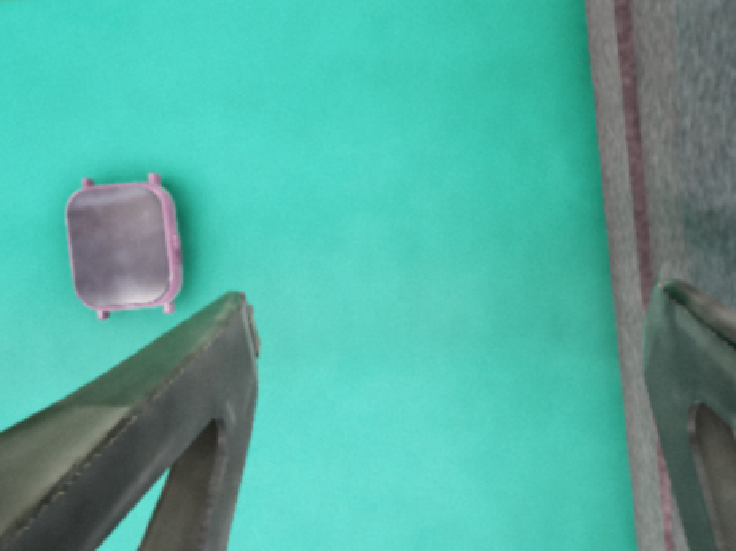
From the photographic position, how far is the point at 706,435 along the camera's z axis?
7.8 centimetres

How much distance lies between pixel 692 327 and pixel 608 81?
14.0 cm

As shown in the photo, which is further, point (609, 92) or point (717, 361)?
point (609, 92)

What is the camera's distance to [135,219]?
219 mm

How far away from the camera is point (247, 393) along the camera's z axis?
0.091 metres

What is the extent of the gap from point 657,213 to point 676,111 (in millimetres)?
32

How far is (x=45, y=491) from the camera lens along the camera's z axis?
48mm

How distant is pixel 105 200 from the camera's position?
0.722 ft

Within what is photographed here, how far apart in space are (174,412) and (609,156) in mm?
174

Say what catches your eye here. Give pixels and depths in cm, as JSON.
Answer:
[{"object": "watch", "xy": [116, 259], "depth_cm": 22.1}]

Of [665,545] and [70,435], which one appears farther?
[665,545]

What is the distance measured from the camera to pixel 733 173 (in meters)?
0.115

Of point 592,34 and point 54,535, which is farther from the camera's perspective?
point 592,34

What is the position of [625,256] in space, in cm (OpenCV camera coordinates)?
(8.5, -0.6, 19.0)

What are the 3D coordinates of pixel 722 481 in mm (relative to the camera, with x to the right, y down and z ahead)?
(47, 27, 75)

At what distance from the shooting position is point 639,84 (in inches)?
6.76

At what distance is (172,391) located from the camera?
0.066 meters
